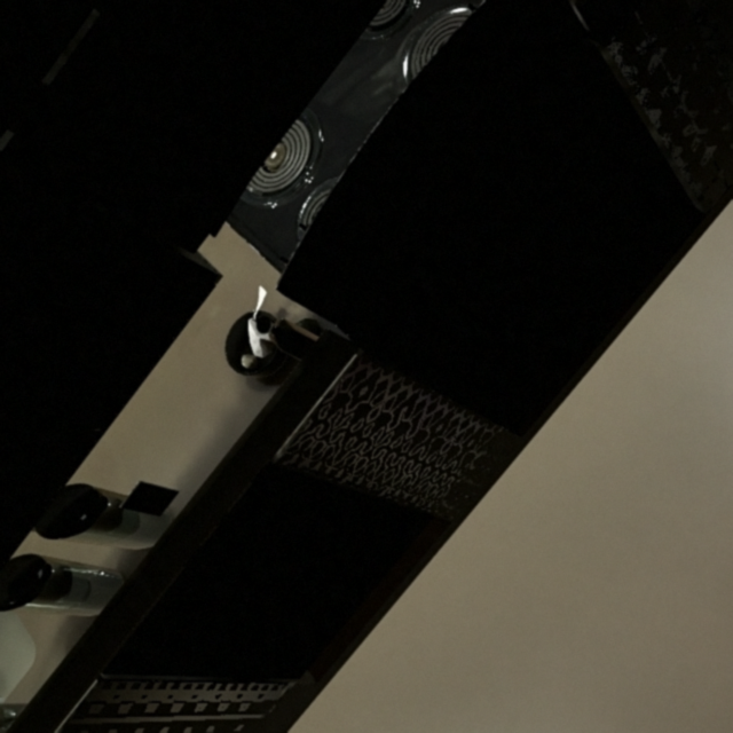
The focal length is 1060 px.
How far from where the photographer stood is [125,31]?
141.7cm

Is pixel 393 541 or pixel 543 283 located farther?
pixel 393 541

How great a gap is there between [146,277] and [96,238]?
129 mm

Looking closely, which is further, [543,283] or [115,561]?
[543,283]

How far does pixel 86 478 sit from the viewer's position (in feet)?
7.965

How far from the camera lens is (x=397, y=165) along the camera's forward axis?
6.344ft

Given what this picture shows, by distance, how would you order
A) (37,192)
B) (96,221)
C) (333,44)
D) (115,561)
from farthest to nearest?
1. (115,561)
2. (333,44)
3. (96,221)
4. (37,192)

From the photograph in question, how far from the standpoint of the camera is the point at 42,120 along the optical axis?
55.85 inches

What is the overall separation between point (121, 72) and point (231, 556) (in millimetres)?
1222

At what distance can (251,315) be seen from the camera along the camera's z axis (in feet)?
7.408

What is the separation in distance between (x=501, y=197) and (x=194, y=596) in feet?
3.606

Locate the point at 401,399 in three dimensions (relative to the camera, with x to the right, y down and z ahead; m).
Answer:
(0.079, 0.074, 2.389)

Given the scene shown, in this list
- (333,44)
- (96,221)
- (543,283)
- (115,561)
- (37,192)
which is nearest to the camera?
(37,192)

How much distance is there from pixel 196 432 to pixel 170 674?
0.618m

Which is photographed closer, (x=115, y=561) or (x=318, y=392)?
(x=318, y=392)

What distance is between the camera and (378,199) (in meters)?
1.958

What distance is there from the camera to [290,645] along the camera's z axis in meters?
2.798

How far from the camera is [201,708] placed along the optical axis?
2.687 metres

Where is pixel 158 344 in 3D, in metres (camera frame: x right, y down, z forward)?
(-0.352, -0.038, 1.789)

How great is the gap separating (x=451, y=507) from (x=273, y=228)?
103.4cm

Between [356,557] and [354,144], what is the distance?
1.070m

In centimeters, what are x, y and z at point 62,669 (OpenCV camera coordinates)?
(-62.6, 62.4, 217.7)

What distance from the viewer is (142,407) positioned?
7.869 feet
